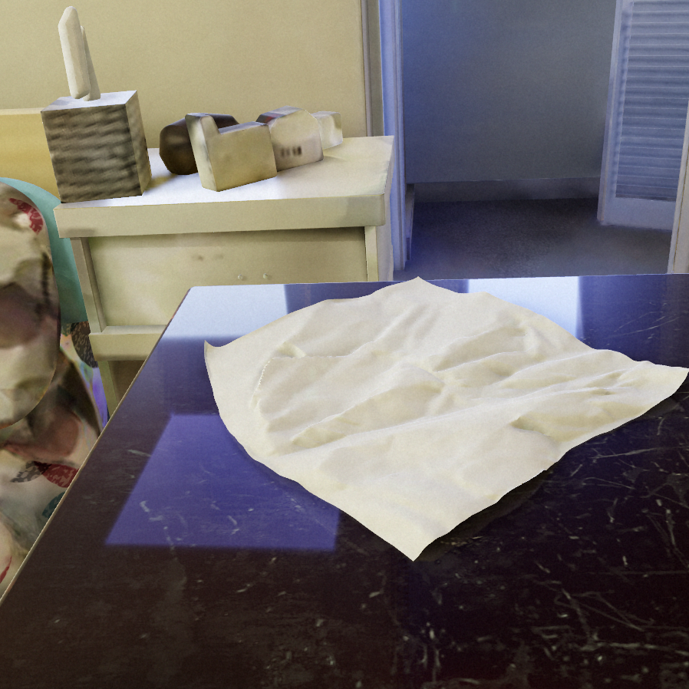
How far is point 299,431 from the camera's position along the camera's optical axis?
394 mm

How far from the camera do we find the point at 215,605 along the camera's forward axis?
0.301m

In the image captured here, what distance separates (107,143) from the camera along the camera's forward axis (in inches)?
43.41

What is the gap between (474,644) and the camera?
278 mm

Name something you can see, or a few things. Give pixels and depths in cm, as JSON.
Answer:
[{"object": "striped box", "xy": [86, 163], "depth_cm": 111.1}, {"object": "white napkin", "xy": [298, 411], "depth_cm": 40.6}]

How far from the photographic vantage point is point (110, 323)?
3.968ft

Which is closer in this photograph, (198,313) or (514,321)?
(514,321)

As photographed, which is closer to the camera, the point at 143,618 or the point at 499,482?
the point at 143,618

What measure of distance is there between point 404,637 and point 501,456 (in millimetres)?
105

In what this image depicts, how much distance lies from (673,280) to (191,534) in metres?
0.358

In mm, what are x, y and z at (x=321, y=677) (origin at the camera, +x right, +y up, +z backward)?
(-8, -110, -270)

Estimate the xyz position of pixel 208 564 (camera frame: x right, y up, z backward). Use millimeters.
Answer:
(-54, -87, -321)

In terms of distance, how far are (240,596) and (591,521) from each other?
143mm

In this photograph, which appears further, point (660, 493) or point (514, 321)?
point (514, 321)

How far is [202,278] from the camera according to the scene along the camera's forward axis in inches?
45.73

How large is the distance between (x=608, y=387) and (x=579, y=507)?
0.095 m

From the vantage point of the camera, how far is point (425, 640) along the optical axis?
28.1cm

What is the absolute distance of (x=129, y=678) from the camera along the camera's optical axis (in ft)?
0.898
